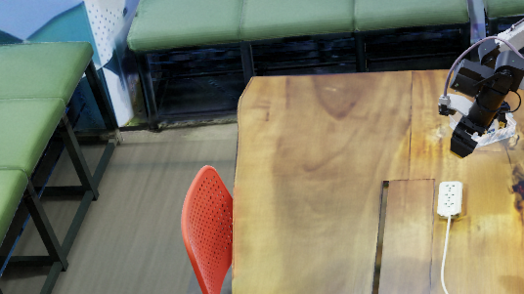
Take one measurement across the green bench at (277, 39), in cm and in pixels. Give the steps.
True size ≈ 135.9 cm
Edge pixels: (135, 60), (469, 13)
Size in the image = √((469 - 135)² + (60 - 13)²) = 337 px
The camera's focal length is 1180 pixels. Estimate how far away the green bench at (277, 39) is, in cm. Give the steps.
Depth = focal length · true size / size in the image = 1180 · 135.9 / 337 = 475.9 cm
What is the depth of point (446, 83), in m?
2.728
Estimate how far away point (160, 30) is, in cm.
471.6
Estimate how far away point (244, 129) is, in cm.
354.4
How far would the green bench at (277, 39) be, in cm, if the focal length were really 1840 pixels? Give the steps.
Depth = focal length · true size / size in the image = 1840 · 135.9 / 337 = 742.0 cm
